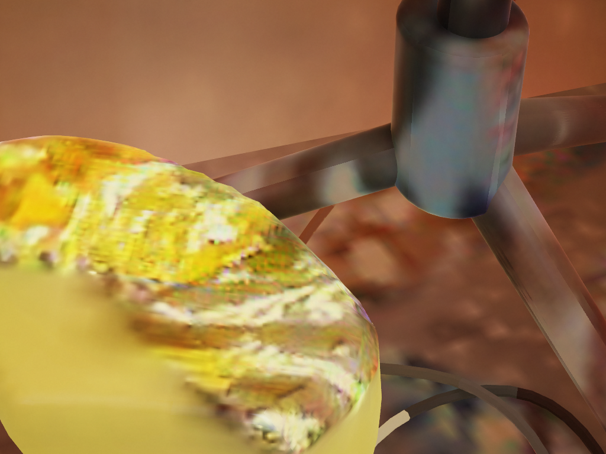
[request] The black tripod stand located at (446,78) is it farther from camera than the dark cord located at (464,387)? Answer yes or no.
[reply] no
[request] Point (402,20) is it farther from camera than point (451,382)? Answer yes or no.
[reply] no
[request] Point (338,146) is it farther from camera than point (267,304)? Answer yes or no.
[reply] yes
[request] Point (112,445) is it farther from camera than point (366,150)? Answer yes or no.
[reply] no
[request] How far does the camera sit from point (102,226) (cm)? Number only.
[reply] 29.9
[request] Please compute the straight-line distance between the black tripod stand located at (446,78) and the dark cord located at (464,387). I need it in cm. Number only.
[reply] 13.3
